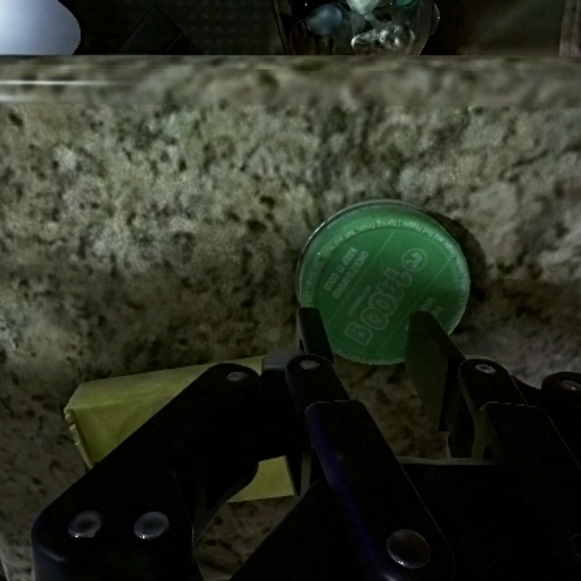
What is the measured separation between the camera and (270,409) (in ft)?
0.387

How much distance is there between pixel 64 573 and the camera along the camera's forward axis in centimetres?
7.2

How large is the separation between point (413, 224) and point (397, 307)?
0.123 feet

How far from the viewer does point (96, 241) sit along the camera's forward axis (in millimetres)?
215

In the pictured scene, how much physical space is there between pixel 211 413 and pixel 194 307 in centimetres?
13.0

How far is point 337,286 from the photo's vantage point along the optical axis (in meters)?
0.208

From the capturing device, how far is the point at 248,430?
0.117 meters

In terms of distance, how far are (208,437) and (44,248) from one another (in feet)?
0.507

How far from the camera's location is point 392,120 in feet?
0.634

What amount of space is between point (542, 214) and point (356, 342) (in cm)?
9.5

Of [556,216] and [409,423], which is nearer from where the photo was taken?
[556,216]

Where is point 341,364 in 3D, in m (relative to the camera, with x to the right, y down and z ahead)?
(0.024, 0.035, 0.243)

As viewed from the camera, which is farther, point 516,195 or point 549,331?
point 549,331

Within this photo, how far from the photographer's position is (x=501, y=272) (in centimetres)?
22.3

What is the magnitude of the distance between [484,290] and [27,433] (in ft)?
0.784

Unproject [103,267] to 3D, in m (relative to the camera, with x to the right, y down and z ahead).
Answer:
(-0.084, -0.011, 0.220)

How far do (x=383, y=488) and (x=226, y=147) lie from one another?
152 mm

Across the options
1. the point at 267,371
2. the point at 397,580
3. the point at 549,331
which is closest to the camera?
the point at 397,580

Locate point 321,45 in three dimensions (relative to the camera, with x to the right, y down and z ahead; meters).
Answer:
(0.048, -0.382, 0.746)

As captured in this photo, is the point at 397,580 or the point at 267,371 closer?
the point at 397,580

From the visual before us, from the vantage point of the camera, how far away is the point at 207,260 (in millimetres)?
219

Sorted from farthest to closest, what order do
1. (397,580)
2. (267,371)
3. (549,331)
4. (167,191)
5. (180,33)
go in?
(180,33), (549,331), (167,191), (267,371), (397,580)

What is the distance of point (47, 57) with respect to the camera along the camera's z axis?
193 millimetres
